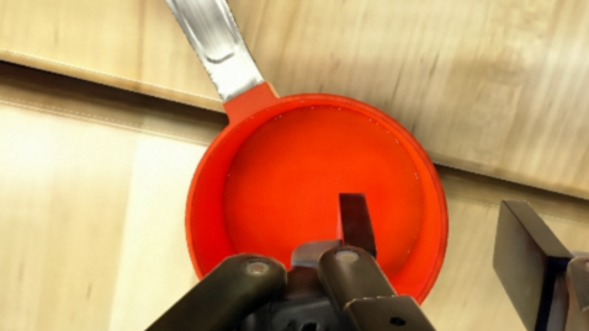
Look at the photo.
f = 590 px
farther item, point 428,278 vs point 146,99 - Point 146,99.
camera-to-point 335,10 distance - 18.6 cm.
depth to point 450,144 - 20.2 cm.
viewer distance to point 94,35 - 18.8 cm.
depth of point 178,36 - 18.9 cm.
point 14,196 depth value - 20.6 cm.
